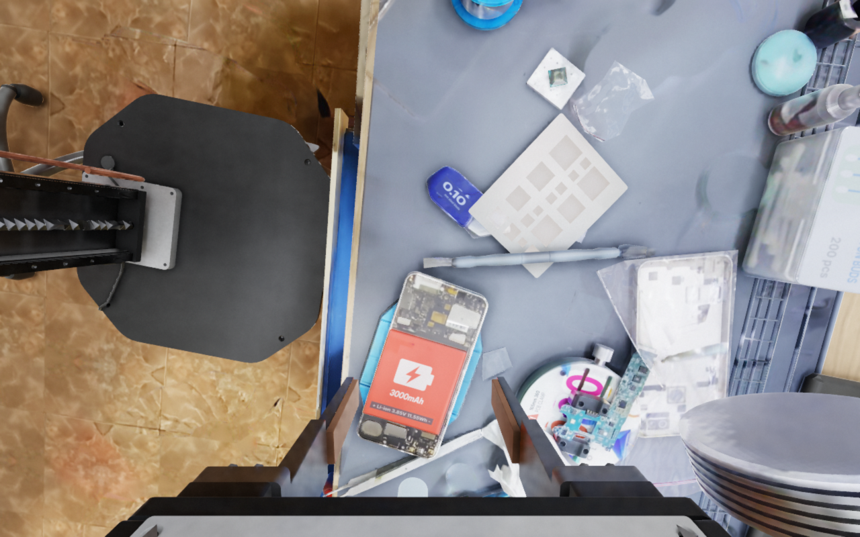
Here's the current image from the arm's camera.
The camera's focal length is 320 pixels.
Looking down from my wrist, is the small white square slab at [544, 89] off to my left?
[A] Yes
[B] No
[B]
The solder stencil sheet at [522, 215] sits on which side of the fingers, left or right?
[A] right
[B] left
[A]
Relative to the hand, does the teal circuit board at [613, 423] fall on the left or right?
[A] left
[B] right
[B]
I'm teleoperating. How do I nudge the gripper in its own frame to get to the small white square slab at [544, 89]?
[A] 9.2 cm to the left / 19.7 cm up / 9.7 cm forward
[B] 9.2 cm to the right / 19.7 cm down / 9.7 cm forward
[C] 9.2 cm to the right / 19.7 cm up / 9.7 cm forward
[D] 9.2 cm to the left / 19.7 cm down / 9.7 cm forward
[C]
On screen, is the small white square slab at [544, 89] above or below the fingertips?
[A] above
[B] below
[A]
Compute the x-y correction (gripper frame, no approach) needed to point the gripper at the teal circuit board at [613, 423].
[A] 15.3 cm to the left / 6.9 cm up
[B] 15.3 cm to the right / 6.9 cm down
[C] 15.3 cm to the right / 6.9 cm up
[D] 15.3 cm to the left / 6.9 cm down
[B]
